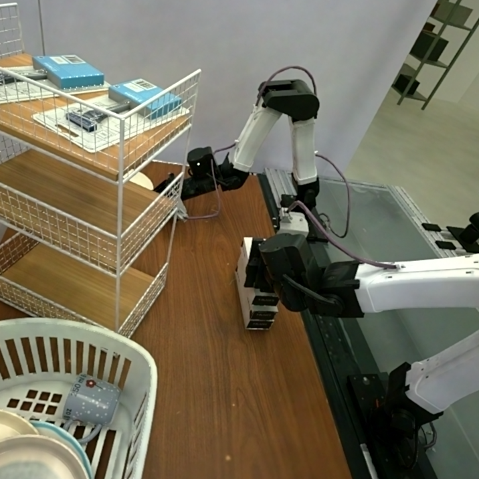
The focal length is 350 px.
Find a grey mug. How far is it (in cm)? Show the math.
Position in the image: (93, 409)
Edges: (65, 402), (112, 420)
Size in pixels = sqrt((112 - 65)^2 + (420 - 402)^2) = 50 px
True size: about 7.6 cm
Distance = focal length * true size / size in pixels = 350 * 7.6 / 50 = 53.2 cm
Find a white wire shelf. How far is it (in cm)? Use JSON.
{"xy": [122, 132], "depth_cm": 34.2}
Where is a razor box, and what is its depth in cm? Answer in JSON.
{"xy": [261, 326], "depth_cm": 77.2}
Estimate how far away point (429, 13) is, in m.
0.998
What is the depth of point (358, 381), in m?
0.705
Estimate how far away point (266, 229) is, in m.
1.041
